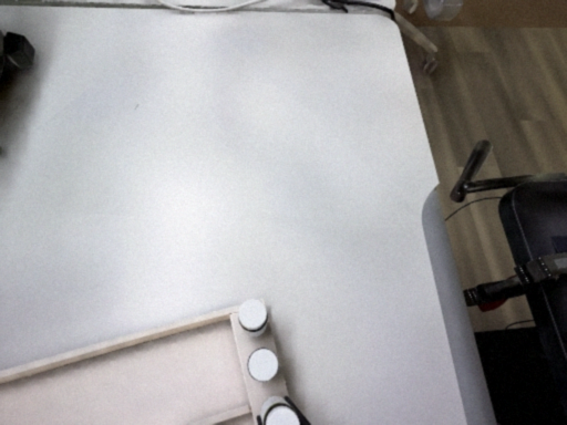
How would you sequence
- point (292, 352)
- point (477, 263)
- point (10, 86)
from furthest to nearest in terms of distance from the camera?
point (477, 263) > point (10, 86) > point (292, 352)

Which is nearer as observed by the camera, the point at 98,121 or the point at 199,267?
the point at 199,267

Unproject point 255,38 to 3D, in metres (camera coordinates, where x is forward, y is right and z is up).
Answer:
(0.516, -0.043, 0.264)

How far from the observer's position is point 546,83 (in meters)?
1.521

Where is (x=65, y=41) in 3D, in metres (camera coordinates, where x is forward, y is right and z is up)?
(0.490, -0.313, 0.246)

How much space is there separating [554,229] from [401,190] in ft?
0.543

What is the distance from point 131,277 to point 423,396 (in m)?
0.321

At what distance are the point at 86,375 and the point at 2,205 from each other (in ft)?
0.720

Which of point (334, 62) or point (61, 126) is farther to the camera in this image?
point (334, 62)

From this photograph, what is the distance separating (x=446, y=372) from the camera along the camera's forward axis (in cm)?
34.5

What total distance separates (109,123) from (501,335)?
942 mm

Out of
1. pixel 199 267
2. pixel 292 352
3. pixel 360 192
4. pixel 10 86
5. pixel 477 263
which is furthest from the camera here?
pixel 477 263

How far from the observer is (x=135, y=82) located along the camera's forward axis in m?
0.468

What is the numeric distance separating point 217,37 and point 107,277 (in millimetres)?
376

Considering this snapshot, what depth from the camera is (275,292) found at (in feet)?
1.200

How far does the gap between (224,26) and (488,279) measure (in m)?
1.117

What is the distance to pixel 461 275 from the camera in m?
1.139

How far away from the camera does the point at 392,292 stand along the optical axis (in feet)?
1.226

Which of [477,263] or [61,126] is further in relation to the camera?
[477,263]

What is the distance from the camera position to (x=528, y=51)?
5.240 ft

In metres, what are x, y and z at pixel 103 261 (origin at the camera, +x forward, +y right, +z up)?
(0.368, -0.194, -0.053)

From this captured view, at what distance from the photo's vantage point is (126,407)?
0.313 metres

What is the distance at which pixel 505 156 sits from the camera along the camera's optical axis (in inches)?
52.99
